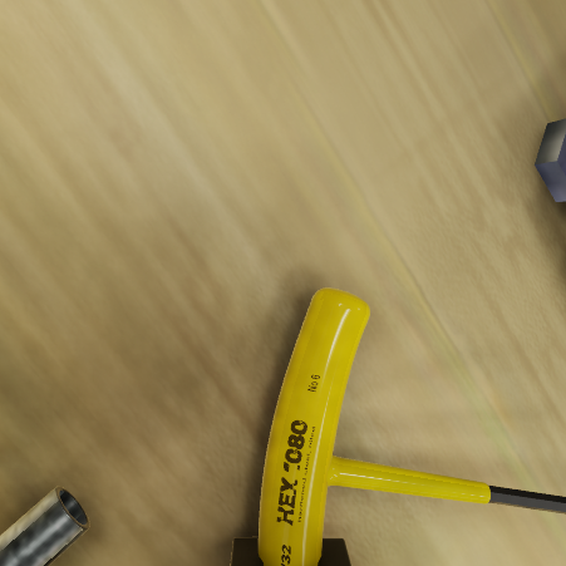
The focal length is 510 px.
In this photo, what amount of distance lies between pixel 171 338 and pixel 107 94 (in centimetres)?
5.7

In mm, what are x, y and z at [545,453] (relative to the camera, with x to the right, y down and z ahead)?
(80, 52, 162)

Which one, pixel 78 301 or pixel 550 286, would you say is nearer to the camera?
pixel 78 301

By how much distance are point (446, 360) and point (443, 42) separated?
9.0cm

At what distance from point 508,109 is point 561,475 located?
0.114 meters

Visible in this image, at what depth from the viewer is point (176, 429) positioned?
0.121m

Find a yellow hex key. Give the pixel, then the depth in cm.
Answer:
(293, 452), 11.3 cm

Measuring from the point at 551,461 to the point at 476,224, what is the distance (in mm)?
78

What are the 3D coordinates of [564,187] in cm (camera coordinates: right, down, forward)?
(8.3, -2.8, 15.1)

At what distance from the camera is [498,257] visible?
0.152m

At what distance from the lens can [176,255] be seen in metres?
0.118

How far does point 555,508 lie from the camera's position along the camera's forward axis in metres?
0.123

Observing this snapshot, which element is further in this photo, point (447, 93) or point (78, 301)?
point (447, 93)

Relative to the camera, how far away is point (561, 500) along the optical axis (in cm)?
12.4

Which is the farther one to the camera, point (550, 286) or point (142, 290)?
point (550, 286)

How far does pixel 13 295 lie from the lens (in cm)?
10.6

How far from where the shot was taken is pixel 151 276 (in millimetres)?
116

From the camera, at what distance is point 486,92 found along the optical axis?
0.146 meters
